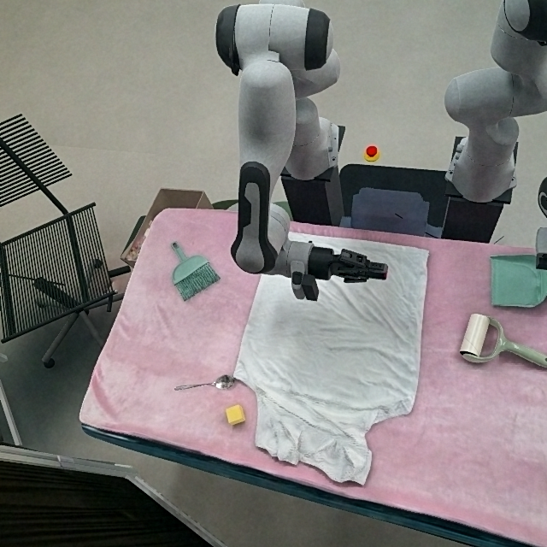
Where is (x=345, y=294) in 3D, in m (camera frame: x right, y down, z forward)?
(0.192, 0.056, 1.329)

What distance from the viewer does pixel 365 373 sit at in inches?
48.67

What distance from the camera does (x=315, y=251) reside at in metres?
1.136

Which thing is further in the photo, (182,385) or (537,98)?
(182,385)

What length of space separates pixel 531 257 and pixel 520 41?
551 millimetres

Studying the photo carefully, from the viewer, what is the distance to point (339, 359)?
1.264m

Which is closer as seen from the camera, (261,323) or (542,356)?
(542,356)

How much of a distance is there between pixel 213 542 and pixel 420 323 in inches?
40.84

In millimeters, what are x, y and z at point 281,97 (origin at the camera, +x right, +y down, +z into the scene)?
(14, -310, 879)

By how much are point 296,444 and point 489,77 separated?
36.18 inches

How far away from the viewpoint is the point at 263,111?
88.6 cm

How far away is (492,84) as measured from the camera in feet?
3.463

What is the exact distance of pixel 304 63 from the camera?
2.979ft

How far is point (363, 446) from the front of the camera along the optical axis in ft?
3.796

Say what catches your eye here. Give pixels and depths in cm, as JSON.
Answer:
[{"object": "green brush", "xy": [185, 281], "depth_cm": 144.2}, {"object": "cream cylindrical roll", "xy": [475, 323], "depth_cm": 119.6}, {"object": "lint roller", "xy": [500, 345], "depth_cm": 116.4}, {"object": "metal spoon", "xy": [226, 380], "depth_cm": 129.9}]

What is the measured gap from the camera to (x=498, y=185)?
1324 mm

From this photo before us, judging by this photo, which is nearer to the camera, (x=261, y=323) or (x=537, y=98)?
(x=537, y=98)

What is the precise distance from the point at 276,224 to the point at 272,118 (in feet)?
0.836
